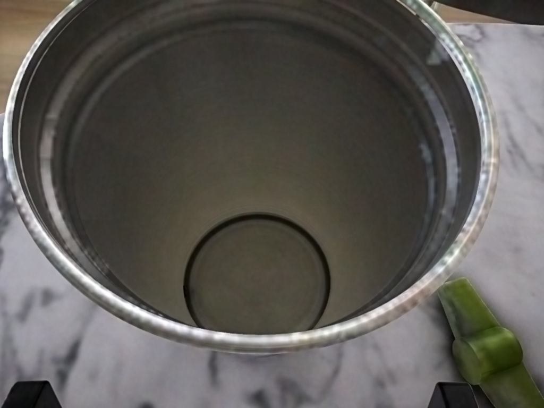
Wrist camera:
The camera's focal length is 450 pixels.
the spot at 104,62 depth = 113 mm
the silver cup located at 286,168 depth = 179 mm
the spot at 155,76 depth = 129 mm
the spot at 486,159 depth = 82 mm
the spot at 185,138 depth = 155 mm
